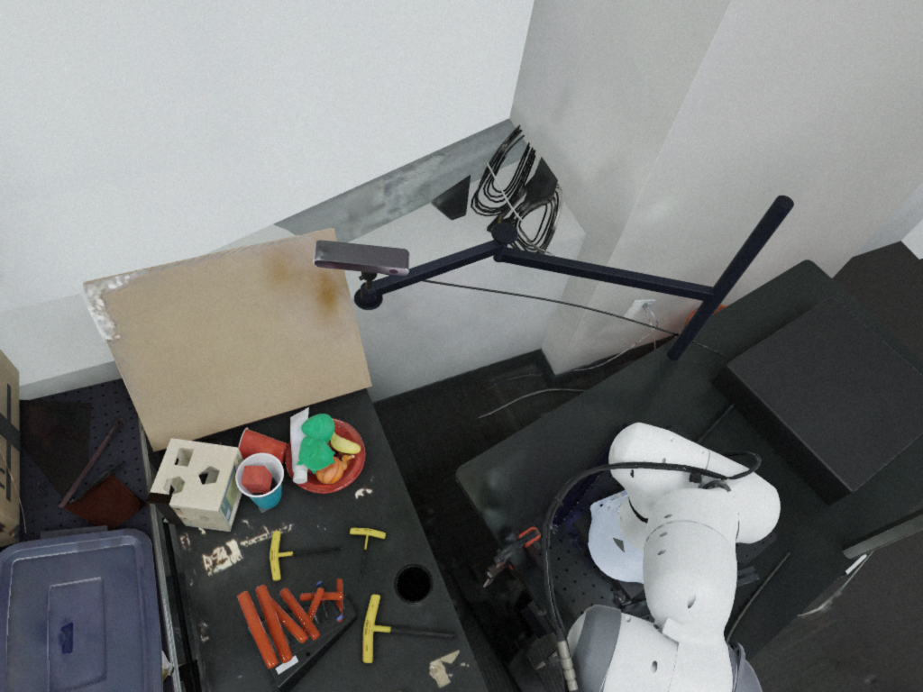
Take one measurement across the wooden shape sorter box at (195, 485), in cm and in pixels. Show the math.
Physical size ≈ 18.9 cm
Endpoints: (190, 526), (201, 442)
Size in the image = √((201 − 190)² + (526 − 442)²) = 85 px
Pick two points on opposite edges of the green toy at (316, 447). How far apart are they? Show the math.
Physical size ≈ 13.3 cm
Endpoints: (314, 473), (321, 413)
Size in the image = √((321 − 314)² + (473 − 413)²) = 60 px
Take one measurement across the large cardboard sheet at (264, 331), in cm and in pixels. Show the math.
Physical size ≈ 51.3 cm
Endpoints: (117, 367), (354, 310)
Size in the image = √((354 − 117)² + (367 − 310)²) = 244 px
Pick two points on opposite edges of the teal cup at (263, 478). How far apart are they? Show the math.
Physical size ≈ 11.4 cm
Endpoints: (242, 461), (281, 493)
Size in the image = √((281 − 242)² + (493 − 461)²) = 50 px
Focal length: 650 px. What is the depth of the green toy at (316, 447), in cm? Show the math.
Distance from the camera = focal length × physical size ÷ size in the image = 650 × 13.3 ÷ 60 = 144.1 cm
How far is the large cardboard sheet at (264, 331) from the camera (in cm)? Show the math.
Distance from the camera = focal length × physical size ÷ size in the image = 650 × 51.3 ÷ 244 = 136.7 cm
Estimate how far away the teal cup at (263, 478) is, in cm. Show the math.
Distance from the camera = focal length × physical size ÷ size in the image = 650 × 11.4 ÷ 50 = 148.2 cm
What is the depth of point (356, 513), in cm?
147.9
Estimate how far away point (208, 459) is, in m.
1.362
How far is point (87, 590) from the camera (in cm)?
121.5
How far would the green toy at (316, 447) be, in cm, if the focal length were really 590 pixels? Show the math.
Distance from the camera = focal length × physical size ÷ size in the image = 590 × 13.3 ÷ 60 = 130.8 cm
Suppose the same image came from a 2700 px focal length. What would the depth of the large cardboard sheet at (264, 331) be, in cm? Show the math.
Distance from the camera = focal length × physical size ÷ size in the image = 2700 × 51.3 ÷ 244 = 567.7 cm
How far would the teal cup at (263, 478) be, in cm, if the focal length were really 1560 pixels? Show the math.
Distance from the camera = focal length × physical size ÷ size in the image = 1560 × 11.4 ÷ 50 = 355.7 cm
